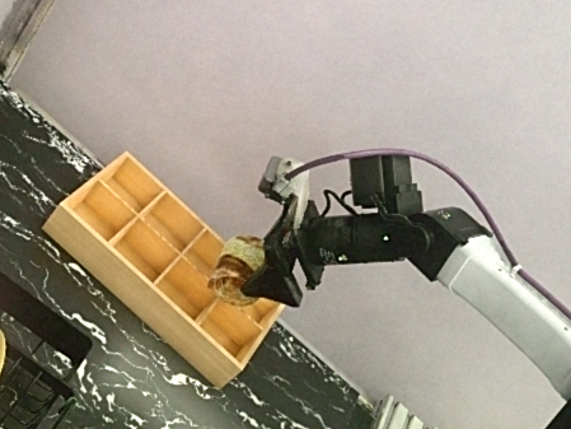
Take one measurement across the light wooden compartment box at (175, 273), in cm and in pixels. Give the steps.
Physical span ≈ 31.3 cm
Edge pixels: (81, 187), (256, 347)
Apparent span = √((256 - 81)² + (347 - 187)²) = 237 px
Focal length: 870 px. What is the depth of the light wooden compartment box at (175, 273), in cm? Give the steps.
Distance = focal length · physical span / apparent span = 870 · 31.3 / 237 = 114.9 cm
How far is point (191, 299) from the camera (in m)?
1.171
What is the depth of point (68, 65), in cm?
125.1
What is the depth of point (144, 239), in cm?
115.4
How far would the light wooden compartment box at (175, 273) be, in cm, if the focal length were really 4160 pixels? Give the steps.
Distance = focal length · physical span / apparent span = 4160 · 31.3 / 237 = 549.4 cm
